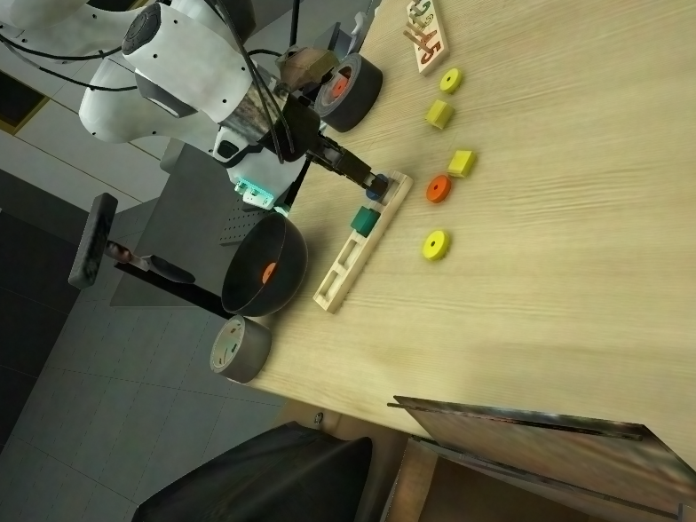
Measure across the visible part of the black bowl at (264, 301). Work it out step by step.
Real size ≈ 15.6 cm
Edge pixels: (244, 316), (291, 221)
Size in the image = sqrt((291 - 244)^2 + (316 - 221)^2) = 106 px
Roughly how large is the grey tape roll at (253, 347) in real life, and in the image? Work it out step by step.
Real size ≈ 9.1 cm
Edge pixels: (229, 378), (252, 320)
Size in the image = sqrt((252 - 229)^2 + (378 - 320)^2) = 62 px
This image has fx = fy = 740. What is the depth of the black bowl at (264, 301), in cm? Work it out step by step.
Depth = focal length * real size / size in the image = 740 * 15.6 / 106 = 108.9 cm
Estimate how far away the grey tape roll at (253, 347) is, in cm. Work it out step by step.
Depth = focal length * real size / size in the image = 740 * 9.1 / 62 = 108.6 cm
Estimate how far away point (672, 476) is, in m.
0.48
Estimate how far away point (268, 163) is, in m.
1.42
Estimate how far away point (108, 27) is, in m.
1.22
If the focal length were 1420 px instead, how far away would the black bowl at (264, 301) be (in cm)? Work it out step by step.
Depth = focal length * real size / size in the image = 1420 * 15.6 / 106 = 209.0 cm
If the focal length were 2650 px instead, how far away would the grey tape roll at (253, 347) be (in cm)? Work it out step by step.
Depth = focal length * real size / size in the image = 2650 * 9.1 / 62 = 389.0 cm
